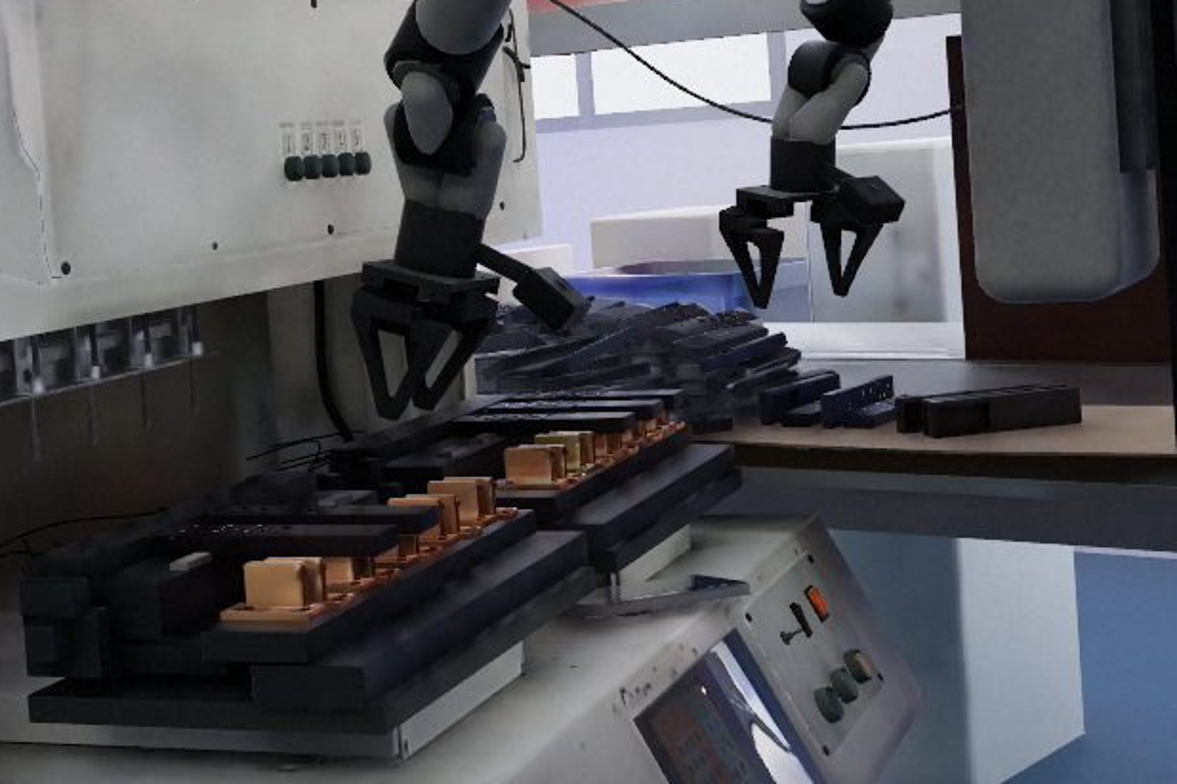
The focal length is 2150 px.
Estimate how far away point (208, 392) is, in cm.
203.8
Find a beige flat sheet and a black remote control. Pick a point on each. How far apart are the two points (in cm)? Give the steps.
Beige flat sheet: at (1092, 435), depth: about 194.8 cm
Black remote control: at (536, 424), depth: about 177.3 cm
Offset in the image plane: about 50.8 cm
Depth offset = 194.8 - 177.3 = 17.5 cm
Distance = sqrt(offset in the image plane^2 + depth offset^2) = sqrt(50.8^2 + 17.5^2) = 53.7 cm
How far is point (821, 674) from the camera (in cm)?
174.5
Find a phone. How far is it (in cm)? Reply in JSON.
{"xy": [622, 596], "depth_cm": 160.1}
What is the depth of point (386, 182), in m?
1.71
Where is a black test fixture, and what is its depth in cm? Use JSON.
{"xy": [454, 607], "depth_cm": 131.5}
